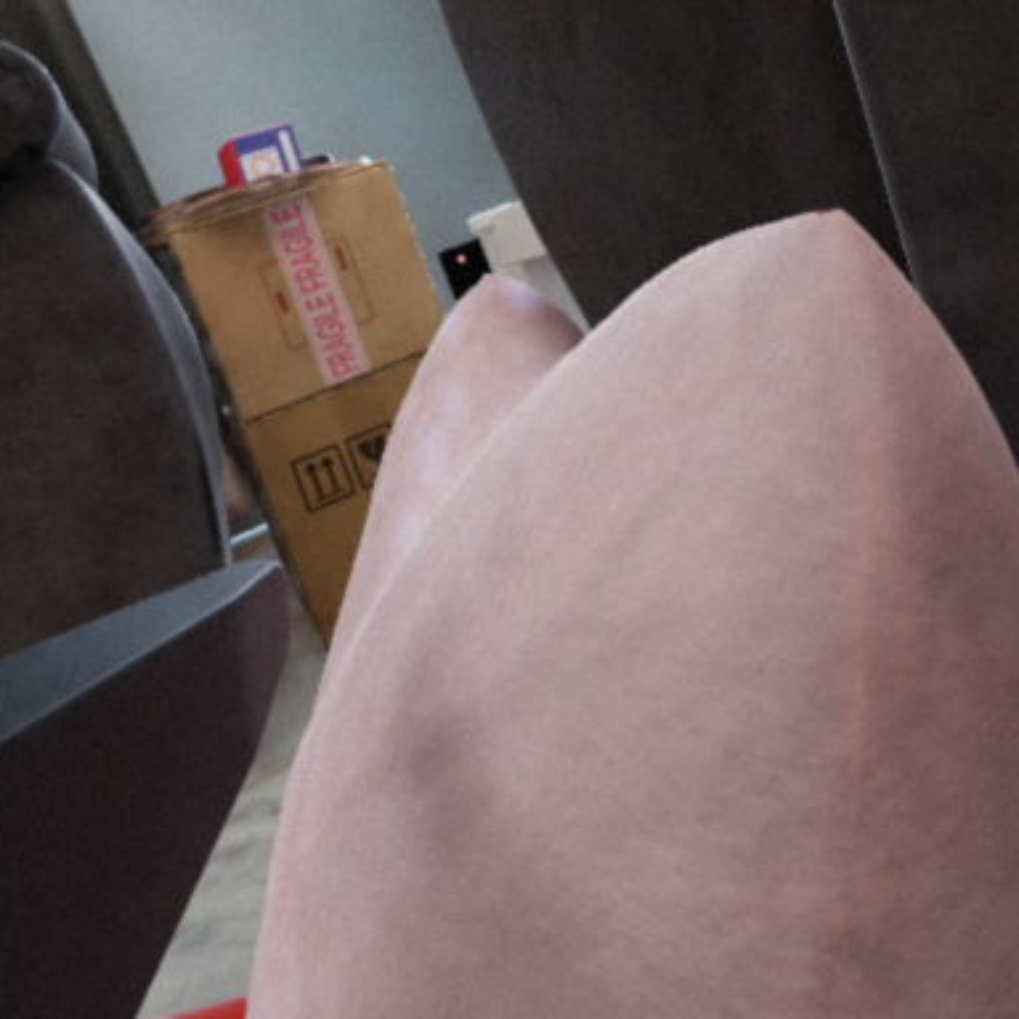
More than 40 cm wide: is that true of the cardboard box seen at (330, 287)? Answer yes or no.
No
Give me the range from the camera to the cardboard box seen at (330, 287). I need it in centimeters. Round it.
97
